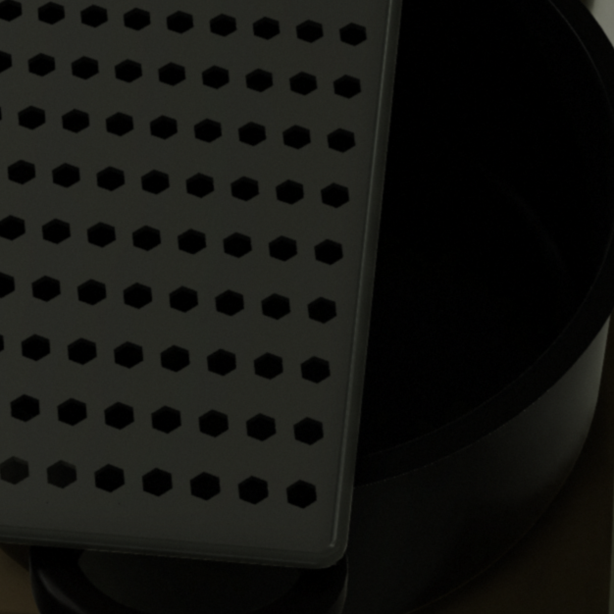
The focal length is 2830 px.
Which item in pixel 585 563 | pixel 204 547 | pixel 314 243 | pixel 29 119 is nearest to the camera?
pixel 204 547

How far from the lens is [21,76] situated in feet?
3.02

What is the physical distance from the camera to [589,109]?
0.94 meters

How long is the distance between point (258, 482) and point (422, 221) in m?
0.21

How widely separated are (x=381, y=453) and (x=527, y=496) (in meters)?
0.10

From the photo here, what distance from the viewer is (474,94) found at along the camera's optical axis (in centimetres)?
102.0

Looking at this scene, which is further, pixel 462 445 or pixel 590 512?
pixel 590 512

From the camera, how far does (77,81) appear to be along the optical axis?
0.92m

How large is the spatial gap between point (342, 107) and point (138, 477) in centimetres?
15.1

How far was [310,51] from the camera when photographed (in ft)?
3.03

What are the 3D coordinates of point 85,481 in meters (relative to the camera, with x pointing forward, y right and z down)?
(0.834, -0.065, 0.051)

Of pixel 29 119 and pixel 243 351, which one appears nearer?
pixel 243 351

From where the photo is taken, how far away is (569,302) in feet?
3.30

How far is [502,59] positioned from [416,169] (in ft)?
0.22

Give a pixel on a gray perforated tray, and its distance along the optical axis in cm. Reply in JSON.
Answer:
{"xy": [334, 13], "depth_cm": 93.4}

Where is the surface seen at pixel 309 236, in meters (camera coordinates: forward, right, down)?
(0.883, 0.001, -0.022)

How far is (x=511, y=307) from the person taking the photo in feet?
3.30

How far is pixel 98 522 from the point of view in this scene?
2.709 feet
